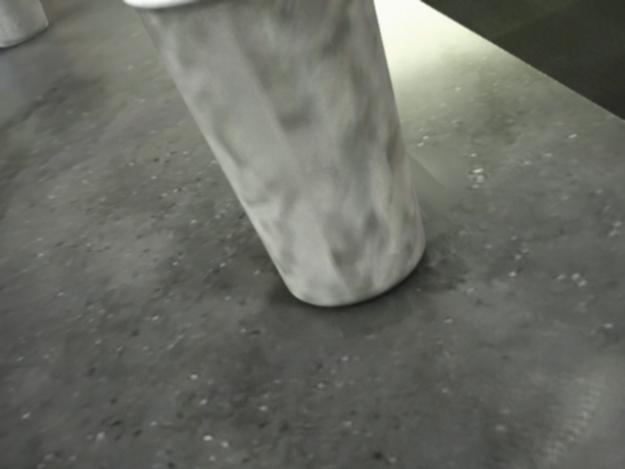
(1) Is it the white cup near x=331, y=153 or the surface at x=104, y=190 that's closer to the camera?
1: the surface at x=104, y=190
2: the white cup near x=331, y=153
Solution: 2: the white cup near x=331, y=153
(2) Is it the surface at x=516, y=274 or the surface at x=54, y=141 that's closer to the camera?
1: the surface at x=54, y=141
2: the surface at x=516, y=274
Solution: 2: the surface at x=516, y=274
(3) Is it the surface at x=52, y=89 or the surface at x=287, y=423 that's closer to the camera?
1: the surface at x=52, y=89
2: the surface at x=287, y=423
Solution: 2: the surface at x=287, y=423
